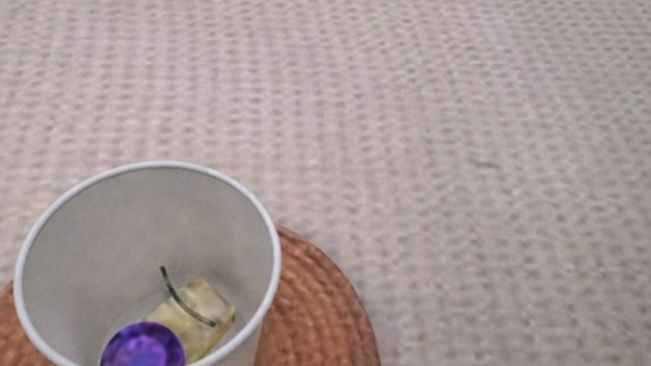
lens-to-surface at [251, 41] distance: 36.4 cm
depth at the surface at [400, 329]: 25.5 cm
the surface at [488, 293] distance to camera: 26.9 cm
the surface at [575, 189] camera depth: 31.2 cm
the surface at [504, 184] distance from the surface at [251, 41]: 16.8 cm
